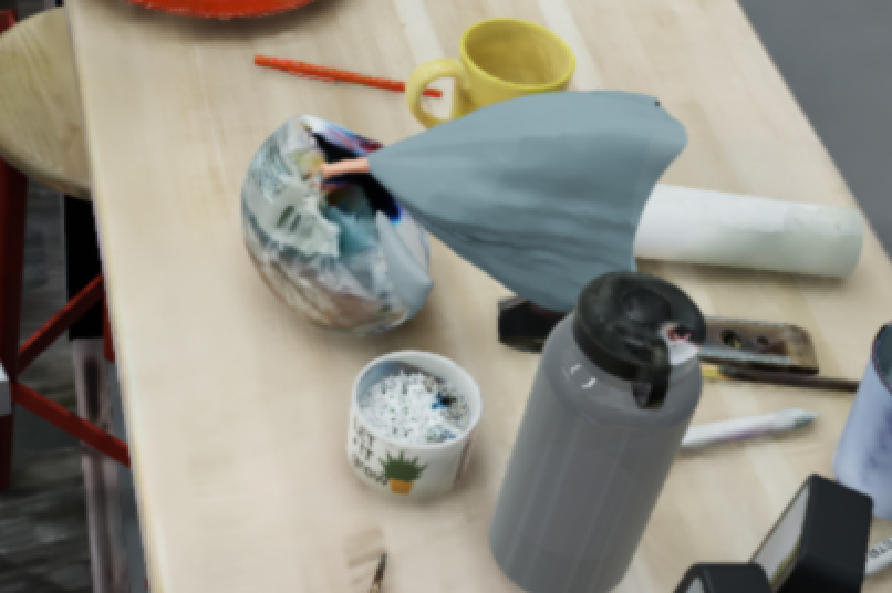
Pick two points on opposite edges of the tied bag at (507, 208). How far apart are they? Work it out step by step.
Real size ≈ 26.7 cm
Edge pixels: (243, 234), (650, 195)
Size in the image = √((650 − 243)² + (234 − 195)²) = 409 px
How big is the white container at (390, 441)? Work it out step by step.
Real size ≈ 9.3 cm
Edge pixels: (406, 497), (422, 351)
Size in the image = √((422 − 406)² + (497 − 351)²) = 147 px
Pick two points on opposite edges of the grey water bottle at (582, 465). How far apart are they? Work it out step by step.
Real size ≈ 8.9 cm
Edge pixels: (515, 442), (661, 493)
Size in the image = √((661 − 515)² + (493 − 442)²) = 155 px
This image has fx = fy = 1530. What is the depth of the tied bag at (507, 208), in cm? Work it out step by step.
Depth = focal length × real size ÷ size in the image = 1530 × 26.7 ÷ 409 = 99.9 cm
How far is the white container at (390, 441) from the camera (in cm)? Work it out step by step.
Depth = focal length × real size ÷ size in the image = 1530 × 9.3 ÷ 147 = 96.8 cm
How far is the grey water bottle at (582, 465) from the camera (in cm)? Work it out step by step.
Depth = focal length × real size ÷ size in the image = 1530 × 8.9 ÷ 155 = 87.9 cm
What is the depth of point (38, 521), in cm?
198.4
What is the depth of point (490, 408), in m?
1.024
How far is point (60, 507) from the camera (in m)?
2.006
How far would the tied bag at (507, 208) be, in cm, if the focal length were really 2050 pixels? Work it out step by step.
Depth = focal length × real size ÷ size in the image = 2050 × 26.7 ÷ 409 = 133.8 cm
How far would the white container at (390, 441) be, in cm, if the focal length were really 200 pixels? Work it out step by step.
Depth = focal length × real size ÷ size in the image = 200 × 9.3 ÷ 147 = 12.7 cm
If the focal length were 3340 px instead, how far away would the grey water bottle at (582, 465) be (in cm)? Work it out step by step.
Depth = focal length × real size ÷ size in the image = 3340 × 8.9 ÷ 155 = 191.8 cm
